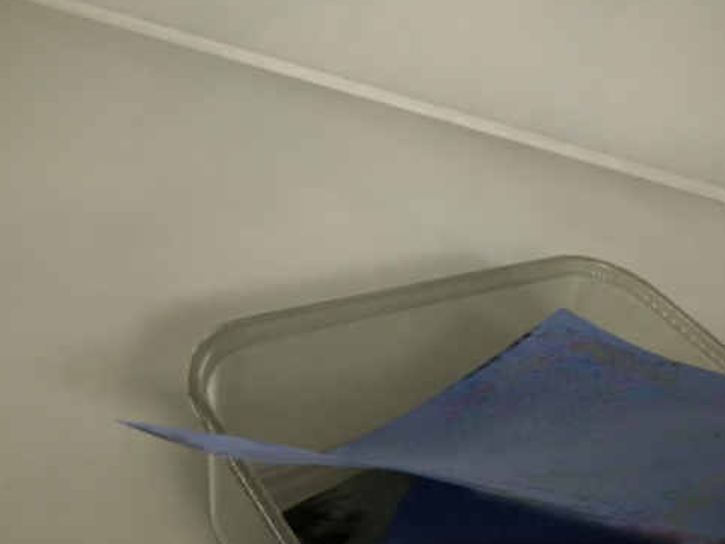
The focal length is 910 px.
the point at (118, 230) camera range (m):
0.34
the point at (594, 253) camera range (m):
0.43
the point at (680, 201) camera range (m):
0.51
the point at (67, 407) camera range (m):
0.27
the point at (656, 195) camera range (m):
0.51
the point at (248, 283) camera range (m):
0.34
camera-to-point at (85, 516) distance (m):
0.24
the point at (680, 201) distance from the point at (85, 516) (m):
0.38
